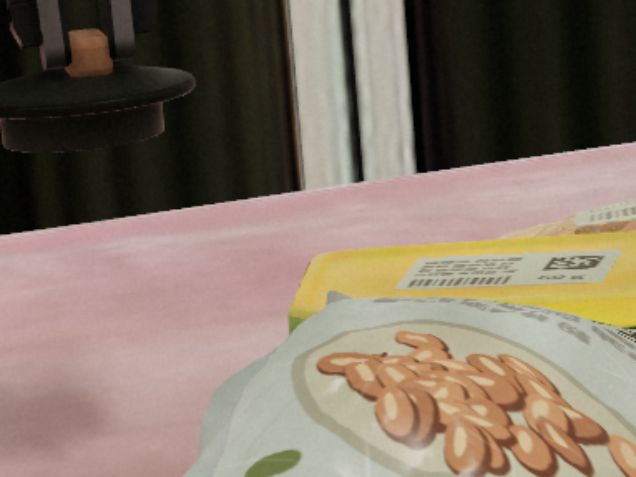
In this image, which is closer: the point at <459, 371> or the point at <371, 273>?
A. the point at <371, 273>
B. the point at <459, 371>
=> B
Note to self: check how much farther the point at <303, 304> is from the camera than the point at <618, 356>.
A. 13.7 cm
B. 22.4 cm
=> A
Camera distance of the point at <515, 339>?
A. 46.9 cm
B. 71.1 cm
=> B
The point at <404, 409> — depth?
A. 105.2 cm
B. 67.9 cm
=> B
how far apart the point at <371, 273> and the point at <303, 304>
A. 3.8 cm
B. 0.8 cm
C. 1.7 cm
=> A
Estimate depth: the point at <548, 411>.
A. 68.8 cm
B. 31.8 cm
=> A
